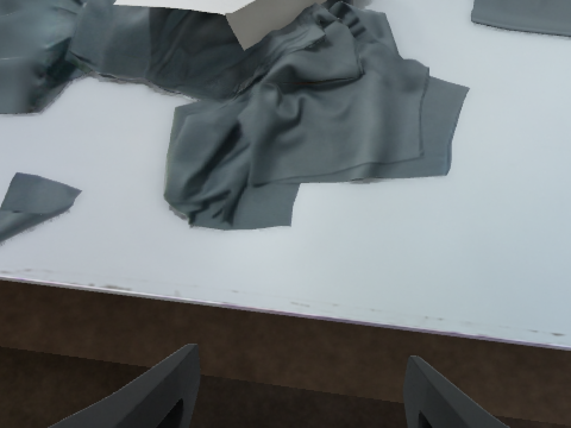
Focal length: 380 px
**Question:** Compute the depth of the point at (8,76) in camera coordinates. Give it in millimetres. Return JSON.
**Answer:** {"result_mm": 368}

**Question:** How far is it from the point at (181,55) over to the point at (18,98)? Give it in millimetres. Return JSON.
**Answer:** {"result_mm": 163}

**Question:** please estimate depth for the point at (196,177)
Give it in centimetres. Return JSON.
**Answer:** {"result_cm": 32.0}

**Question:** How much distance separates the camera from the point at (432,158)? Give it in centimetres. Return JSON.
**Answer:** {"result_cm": 33.5}

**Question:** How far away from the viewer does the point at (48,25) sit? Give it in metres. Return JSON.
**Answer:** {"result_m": 0.384}

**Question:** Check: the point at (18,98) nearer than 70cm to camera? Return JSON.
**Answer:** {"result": true}

